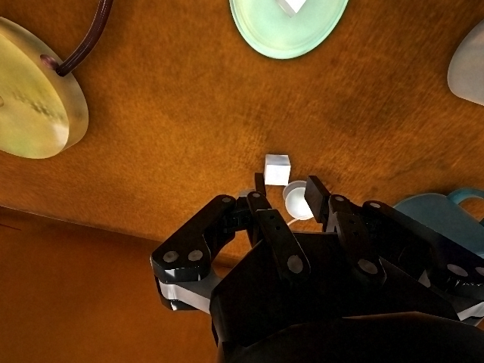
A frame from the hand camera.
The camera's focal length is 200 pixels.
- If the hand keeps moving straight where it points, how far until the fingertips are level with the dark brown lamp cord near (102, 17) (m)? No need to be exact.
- Approx. 0.02 meters.
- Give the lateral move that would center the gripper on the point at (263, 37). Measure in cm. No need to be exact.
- 2 centimeters to the left.
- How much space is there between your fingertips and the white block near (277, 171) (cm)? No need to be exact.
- Approx. 3 centimeters.
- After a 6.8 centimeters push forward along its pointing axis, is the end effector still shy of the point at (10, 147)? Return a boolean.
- False
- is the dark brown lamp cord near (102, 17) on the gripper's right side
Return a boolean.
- False
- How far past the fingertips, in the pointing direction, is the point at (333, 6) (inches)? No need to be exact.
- Approx. 1 inch.
